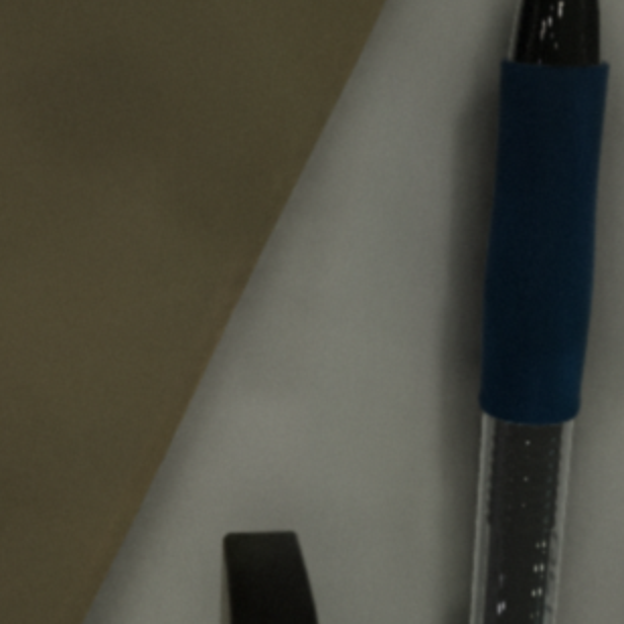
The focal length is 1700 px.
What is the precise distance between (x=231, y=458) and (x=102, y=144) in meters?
0.040

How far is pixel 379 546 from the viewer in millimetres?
203

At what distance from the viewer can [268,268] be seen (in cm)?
19.3

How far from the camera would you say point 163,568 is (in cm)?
20.1

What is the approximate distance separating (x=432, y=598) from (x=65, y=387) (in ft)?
0.169

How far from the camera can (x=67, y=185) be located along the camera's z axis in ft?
0.611

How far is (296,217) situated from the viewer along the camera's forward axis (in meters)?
0.191

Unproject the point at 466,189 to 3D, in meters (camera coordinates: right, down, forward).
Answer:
(0.017, -0.014, 0.192)

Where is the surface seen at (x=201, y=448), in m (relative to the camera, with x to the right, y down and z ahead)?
(-0.013, 0.016, 0.198)

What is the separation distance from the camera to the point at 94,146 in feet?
0.608

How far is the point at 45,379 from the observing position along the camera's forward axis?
19.1 centimetres

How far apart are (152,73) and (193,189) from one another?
0.043ft

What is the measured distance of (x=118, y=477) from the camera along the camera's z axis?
0.192m

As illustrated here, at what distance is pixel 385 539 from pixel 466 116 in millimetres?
51

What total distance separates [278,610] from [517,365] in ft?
0.170

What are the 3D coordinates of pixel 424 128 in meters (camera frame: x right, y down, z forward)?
(0.012, -0.020, 0.190)

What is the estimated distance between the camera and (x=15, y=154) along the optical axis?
18.5cm
